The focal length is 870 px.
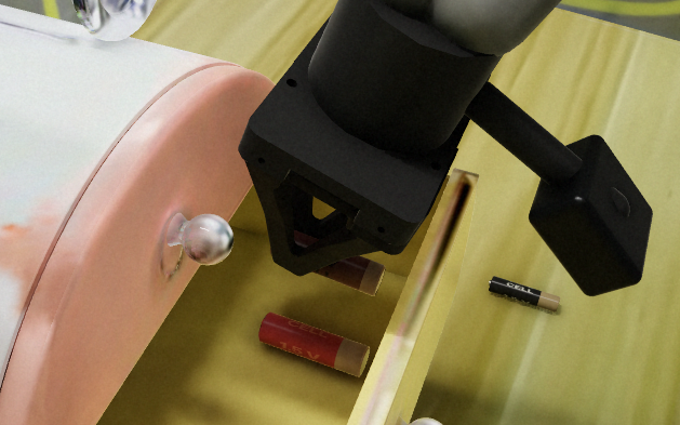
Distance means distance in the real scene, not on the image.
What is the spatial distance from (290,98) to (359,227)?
0.050 metres

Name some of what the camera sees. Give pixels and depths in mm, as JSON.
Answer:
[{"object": "red battery", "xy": [341, 356], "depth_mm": 385}]

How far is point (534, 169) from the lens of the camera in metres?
0.303

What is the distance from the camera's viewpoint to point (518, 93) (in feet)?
2.314

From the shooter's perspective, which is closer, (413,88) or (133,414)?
(413,88)

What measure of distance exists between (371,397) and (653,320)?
1.017ft

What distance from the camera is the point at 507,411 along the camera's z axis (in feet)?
1.630

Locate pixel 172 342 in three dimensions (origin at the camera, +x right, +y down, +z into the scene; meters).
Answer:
(-0.077, 0.060, 0.403)

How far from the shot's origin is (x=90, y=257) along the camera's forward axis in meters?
0.251

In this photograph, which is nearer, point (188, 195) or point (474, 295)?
point (188, 195)

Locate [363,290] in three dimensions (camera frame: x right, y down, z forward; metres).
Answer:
(0.010, 0.033, 0.375)

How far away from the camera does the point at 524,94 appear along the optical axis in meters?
0.705

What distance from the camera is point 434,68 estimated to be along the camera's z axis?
0.882 feet

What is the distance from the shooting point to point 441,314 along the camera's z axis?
39.0cm

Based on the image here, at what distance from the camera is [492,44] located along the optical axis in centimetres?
26.7

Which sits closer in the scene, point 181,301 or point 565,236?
point 565,236

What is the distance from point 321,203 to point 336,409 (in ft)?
0.337
